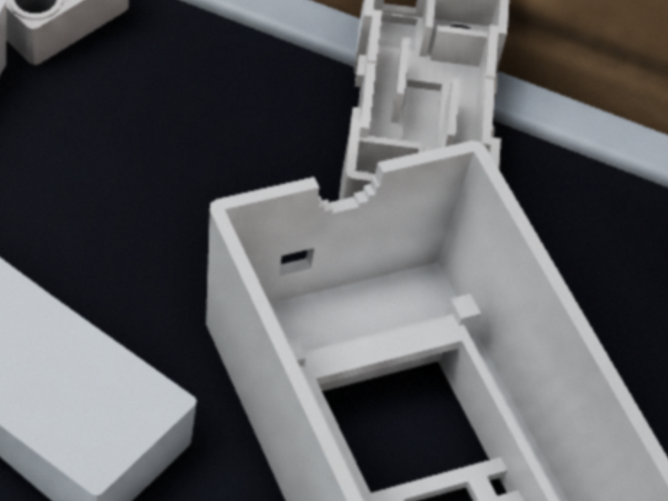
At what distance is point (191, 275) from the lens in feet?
0.837

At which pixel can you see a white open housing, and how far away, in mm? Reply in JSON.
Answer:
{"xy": [448, 300], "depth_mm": 255}

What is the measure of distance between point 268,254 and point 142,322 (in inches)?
0.77

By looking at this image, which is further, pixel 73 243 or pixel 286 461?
pixel 73 243

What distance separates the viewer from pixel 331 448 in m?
0.213

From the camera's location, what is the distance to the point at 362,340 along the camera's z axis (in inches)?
9.47

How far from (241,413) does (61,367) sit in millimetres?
24

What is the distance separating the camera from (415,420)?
0.245m

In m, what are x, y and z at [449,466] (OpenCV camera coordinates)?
(0.014, 0.027, 0.241)

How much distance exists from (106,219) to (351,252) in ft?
0.111

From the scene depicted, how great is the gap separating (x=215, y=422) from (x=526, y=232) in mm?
44

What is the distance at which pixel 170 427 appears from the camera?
22.8 cm

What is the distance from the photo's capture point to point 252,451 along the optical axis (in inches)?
9.41

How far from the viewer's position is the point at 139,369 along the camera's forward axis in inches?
9.18

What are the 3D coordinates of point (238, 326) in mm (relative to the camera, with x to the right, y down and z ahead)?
(-11, 9, 234)

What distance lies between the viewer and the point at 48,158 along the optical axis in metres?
0.264
